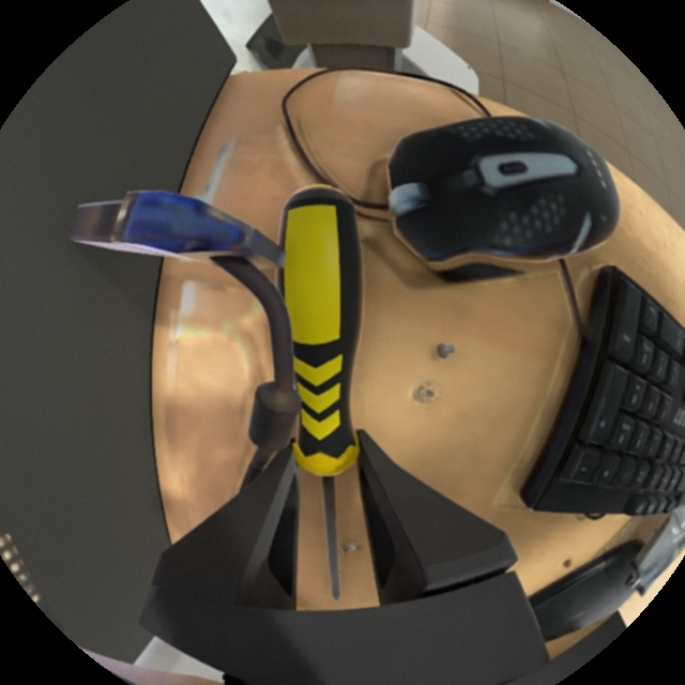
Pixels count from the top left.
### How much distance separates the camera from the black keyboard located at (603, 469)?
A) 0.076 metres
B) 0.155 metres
A)

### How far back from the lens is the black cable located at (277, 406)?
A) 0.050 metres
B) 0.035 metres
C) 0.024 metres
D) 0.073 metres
D)

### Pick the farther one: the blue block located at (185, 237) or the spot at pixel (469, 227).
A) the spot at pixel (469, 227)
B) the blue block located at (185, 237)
A)

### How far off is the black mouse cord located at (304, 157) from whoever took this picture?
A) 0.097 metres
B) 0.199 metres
A)

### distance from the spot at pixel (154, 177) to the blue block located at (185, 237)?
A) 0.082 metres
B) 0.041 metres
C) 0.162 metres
A)

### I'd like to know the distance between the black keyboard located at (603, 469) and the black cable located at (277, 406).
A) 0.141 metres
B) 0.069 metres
A)

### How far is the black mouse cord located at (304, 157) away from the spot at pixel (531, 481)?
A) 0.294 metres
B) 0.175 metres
B)

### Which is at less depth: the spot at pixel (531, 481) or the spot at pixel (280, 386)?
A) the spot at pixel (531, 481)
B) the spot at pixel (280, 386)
B)

